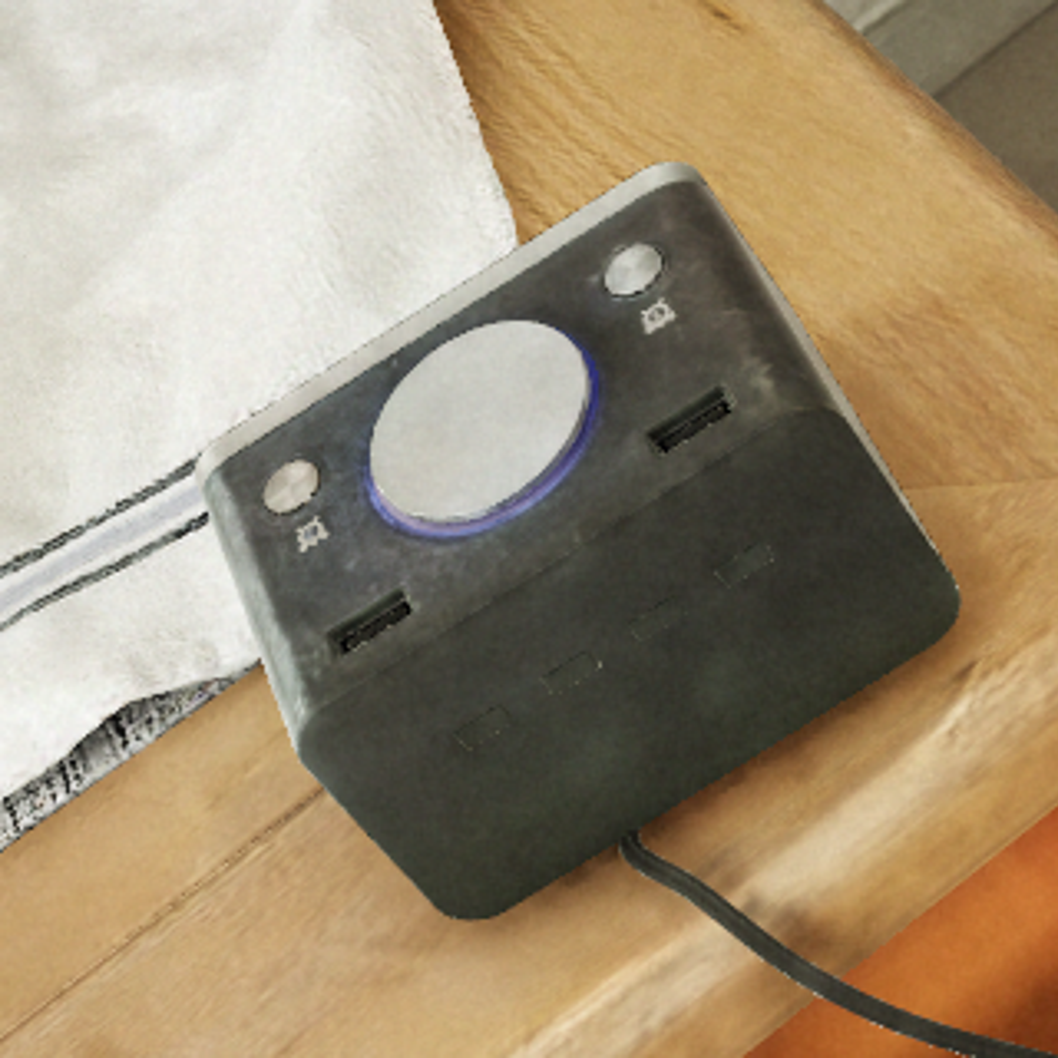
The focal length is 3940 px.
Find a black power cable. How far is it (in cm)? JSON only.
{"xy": [811, 980], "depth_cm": 62.7}
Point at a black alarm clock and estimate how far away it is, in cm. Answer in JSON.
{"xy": [527, 557], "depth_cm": 60.1}
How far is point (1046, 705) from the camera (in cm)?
63.6
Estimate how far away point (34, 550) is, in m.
0.750
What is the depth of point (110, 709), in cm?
70.7
